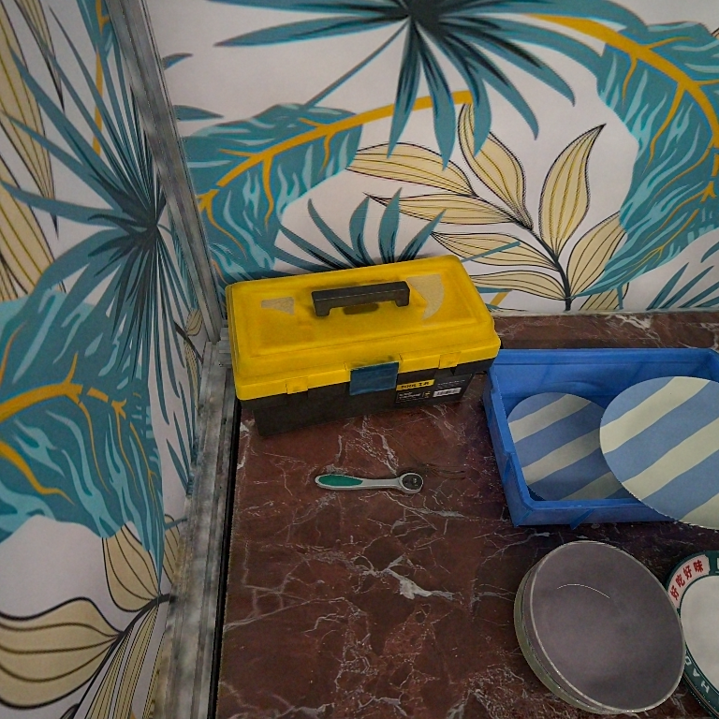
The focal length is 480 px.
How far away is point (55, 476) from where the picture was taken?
34.9 cm

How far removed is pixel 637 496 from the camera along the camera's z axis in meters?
0.54

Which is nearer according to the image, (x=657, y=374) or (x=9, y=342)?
(x=9, y=342)

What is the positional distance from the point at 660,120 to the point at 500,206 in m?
0.23

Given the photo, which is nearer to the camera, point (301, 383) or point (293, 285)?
point (301, 383)

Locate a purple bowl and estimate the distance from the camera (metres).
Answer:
[590,619], 0.541 metres

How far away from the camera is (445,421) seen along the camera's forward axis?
74.1 centimetres

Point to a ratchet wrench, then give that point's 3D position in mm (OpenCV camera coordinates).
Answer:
(331, 480), at (-38, 168, 659)

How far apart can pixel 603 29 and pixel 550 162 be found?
16.6 cm

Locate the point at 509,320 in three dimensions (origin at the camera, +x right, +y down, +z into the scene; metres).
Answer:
(0.278, -0.072, 0.883)

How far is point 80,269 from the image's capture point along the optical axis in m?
0.40

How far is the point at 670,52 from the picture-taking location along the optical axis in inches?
23.31

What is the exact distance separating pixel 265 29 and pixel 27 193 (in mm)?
352

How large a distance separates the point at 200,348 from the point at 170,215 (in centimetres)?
23.3

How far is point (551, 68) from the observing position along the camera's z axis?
594 millimetres

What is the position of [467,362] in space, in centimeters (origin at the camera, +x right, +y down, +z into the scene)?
(14.8, 0.4, 65.1)

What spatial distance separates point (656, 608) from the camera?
51.5 centimetres

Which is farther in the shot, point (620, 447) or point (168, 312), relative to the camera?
point (168, 312)

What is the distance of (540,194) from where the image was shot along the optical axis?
733mm
